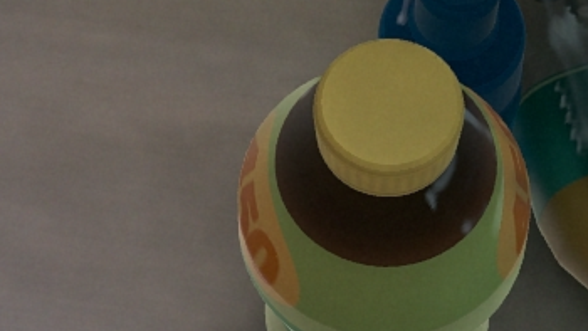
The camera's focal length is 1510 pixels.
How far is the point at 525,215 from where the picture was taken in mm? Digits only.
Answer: 356
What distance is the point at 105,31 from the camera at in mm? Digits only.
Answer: 524
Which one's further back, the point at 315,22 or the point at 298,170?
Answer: point at 315,22
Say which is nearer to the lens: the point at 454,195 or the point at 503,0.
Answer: point at 454,195
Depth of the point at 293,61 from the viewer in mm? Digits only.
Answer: 518
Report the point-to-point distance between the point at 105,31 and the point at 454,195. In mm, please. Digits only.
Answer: 226
